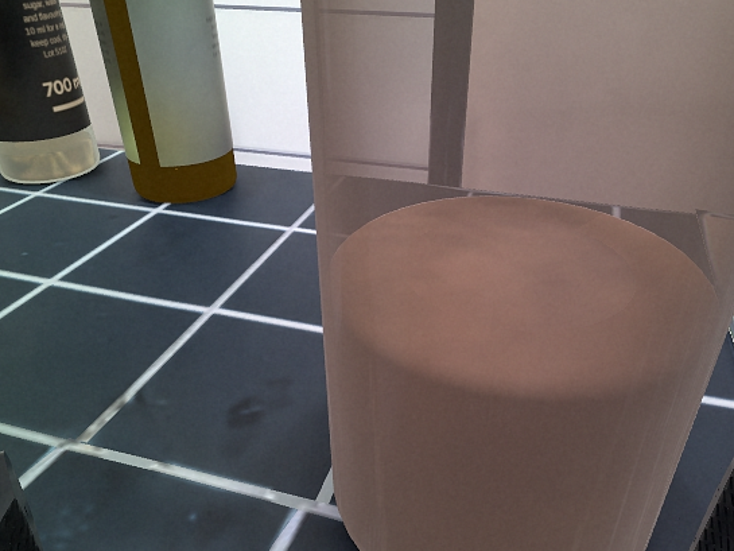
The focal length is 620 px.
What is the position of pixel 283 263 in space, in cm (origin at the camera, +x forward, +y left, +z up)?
(35.9, 4.8, 0.6)

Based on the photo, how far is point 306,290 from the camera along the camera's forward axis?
33.2 centimetres

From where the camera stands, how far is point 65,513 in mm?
207

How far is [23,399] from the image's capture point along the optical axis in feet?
0.850

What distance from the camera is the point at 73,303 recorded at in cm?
32.4

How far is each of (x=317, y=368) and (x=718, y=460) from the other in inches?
6.41

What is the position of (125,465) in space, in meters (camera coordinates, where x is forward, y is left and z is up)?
(0.226, 0.089, -0.070)

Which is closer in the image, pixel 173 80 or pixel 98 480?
pixel 98 480

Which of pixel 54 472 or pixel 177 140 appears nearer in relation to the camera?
pixel 54 472

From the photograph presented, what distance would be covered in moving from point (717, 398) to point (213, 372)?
0.703 ft

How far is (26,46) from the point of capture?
42.7 cm

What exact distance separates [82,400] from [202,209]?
7.64 inches

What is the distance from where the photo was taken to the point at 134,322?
308 millimetres

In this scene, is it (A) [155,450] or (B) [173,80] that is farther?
(B) [173,80]

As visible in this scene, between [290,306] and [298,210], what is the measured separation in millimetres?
119

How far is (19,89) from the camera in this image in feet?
1.426

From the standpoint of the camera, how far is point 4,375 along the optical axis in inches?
10.77
